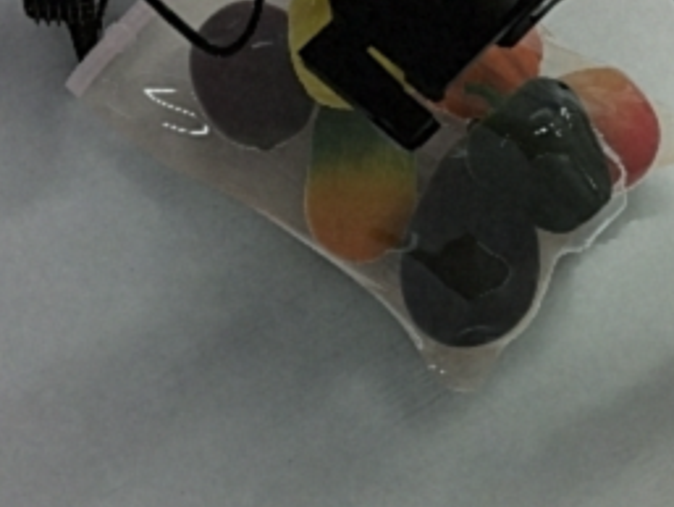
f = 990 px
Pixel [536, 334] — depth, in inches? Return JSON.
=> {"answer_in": 22.6}
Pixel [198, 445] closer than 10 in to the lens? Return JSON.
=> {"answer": false}
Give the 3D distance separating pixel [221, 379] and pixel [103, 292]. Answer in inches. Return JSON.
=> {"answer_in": 3.5}
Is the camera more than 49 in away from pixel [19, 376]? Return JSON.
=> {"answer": false}
